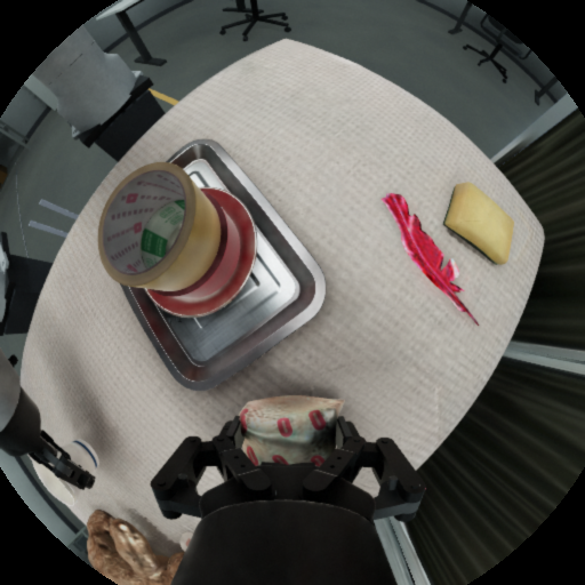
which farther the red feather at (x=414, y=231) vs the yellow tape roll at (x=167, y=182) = red feather
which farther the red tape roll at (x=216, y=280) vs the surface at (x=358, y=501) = red tape roll at (x=216, y=280)
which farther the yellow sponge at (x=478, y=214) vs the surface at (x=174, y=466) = yellow sponge at (x=478, y=214)
